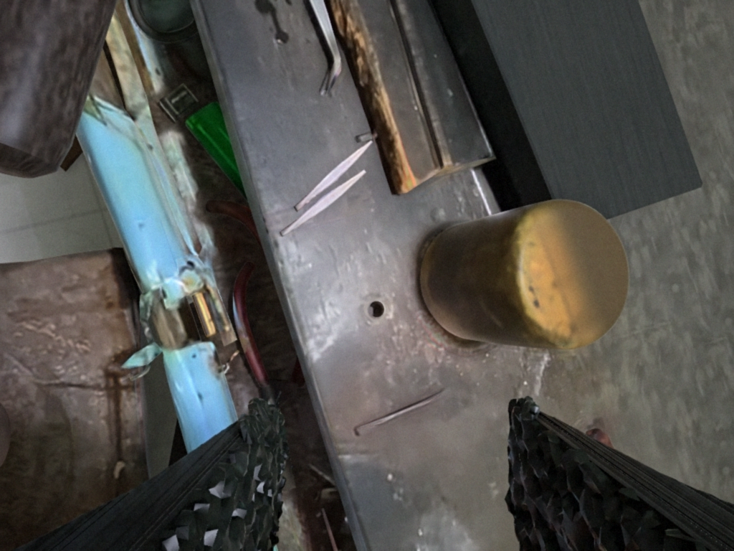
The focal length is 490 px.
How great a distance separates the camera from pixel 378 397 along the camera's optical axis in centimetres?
22.9

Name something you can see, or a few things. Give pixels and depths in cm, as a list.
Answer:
- dark grooved board (440,79): 23.1 cm
- brown wooden board (392,120): 22.5 cm
- tweezers (324,29): 22.9 cm
- brass cylinder (553,270): 17.6 cm
- thin pale strip (337,191): 22.9 cm

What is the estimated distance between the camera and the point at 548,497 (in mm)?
71

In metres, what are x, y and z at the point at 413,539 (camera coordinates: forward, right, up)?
(0.229, 0.021, -0.122)

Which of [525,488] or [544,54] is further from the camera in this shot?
[544,54]

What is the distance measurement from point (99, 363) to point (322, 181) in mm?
142

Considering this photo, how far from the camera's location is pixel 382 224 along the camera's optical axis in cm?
23.7

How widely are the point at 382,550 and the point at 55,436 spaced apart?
162 millimetres

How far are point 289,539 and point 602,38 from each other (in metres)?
0.31

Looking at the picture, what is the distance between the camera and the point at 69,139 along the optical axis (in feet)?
0.38

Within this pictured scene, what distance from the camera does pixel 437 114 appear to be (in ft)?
0.75

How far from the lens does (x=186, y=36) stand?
289 millimetres

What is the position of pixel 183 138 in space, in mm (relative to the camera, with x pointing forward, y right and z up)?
(288, -107, 80)

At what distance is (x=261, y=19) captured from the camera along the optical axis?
0.23 metres

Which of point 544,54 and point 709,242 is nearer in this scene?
point 544,54

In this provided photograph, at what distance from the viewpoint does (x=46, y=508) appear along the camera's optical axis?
0.756 feet

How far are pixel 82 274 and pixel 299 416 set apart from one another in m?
0.14
